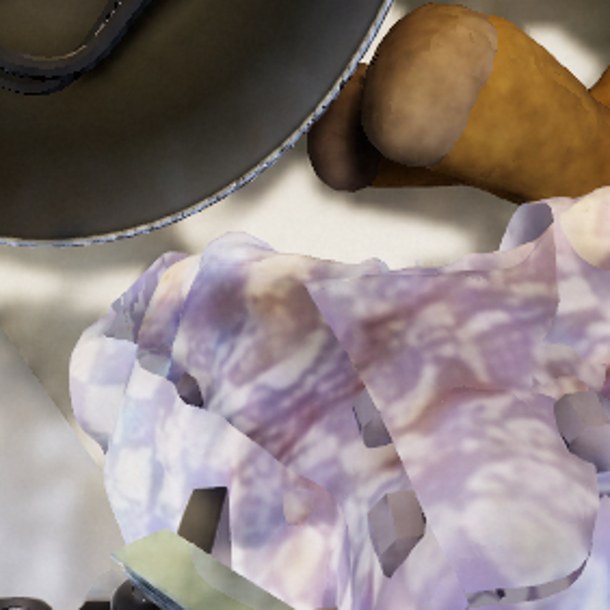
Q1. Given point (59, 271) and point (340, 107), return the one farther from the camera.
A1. Point (59, 271)

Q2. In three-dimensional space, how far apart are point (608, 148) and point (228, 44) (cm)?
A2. 10.4cm

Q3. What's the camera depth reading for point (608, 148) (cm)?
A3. 19.1cm

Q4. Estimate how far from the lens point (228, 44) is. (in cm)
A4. 22.0cm

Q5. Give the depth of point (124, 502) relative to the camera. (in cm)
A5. 18.8cm

